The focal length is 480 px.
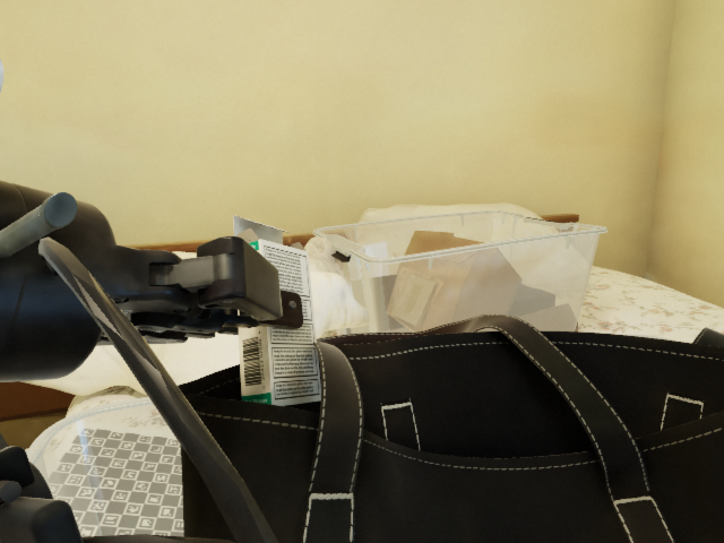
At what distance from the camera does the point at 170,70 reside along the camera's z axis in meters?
1.66

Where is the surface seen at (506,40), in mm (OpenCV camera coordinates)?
(522, -838, 1734)

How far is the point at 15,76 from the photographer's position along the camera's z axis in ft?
5.33

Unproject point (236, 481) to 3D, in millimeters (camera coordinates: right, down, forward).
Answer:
(-18, 31, 71)

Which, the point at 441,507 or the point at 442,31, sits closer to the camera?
the point at 441,507

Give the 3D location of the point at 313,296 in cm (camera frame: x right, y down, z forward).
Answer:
(-8.1, 4.3, 80.5)

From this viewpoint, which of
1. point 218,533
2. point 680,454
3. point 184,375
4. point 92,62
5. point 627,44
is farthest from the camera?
point 627,44

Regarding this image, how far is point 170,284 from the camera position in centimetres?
20.2

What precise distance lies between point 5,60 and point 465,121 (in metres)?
1.60

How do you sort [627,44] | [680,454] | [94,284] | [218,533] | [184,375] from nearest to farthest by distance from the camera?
[94,284] < [218,533] < [680,454] < [184,375] < [627,44]

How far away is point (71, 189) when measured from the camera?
68.22 inches

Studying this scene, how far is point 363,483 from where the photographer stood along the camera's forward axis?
26.0 centimetres

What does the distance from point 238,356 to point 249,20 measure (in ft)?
4.45

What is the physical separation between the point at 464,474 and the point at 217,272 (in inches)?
9.51

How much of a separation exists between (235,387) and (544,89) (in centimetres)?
182.5

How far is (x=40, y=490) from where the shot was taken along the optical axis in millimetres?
119

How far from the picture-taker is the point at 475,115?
1793 millimetres

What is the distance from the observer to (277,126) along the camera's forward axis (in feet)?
5.71

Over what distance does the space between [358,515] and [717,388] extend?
278 mm

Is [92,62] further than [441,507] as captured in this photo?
Yes

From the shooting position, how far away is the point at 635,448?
0.32 meters

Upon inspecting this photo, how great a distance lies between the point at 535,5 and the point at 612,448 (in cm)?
181.5

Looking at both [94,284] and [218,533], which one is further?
[218,533]
